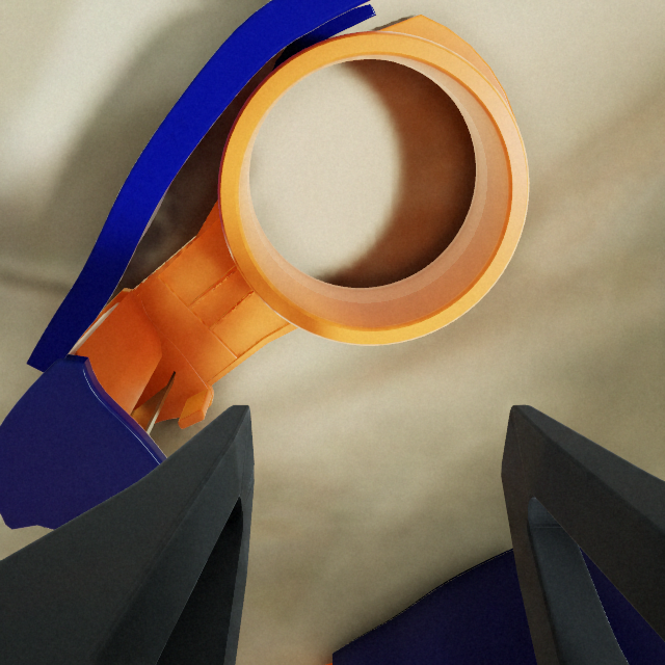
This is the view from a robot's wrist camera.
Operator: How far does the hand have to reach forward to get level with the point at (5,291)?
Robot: around 0.095 m
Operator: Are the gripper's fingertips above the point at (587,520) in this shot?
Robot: yes
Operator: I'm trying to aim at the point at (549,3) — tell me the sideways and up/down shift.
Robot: right by 0.049 m, up by 0.054 m
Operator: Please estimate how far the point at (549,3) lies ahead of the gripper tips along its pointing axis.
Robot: around 0.111 m
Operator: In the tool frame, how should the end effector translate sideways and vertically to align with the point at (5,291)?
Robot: left by 0.103 m, down by 0.022 m
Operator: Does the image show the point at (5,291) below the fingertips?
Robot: no
